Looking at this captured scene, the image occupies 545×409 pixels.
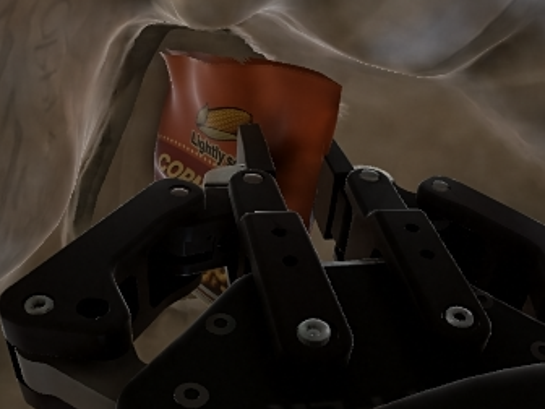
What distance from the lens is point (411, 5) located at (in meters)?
0.118

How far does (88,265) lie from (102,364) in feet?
0.065

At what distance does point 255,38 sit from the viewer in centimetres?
21.8

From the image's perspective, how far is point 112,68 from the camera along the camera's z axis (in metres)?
0.213

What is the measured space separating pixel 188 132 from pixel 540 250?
0.502 ft

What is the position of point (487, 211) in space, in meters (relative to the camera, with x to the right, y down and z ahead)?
(0.054, 0.003, 0.122)

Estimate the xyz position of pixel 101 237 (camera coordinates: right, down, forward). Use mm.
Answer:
(-34, 7, 100)

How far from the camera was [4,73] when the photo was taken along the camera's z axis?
0.364 feet

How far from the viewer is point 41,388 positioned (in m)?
0.084

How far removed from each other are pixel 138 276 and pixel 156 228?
0.43 inches

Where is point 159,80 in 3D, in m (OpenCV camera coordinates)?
(-0.052, -0.057, 0.230)

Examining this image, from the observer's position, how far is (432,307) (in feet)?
0.278

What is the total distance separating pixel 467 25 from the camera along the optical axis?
116 mm

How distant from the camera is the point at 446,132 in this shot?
0.201 metres

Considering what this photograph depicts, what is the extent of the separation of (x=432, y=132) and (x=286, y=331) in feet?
0.508

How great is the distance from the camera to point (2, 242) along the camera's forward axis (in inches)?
4.44
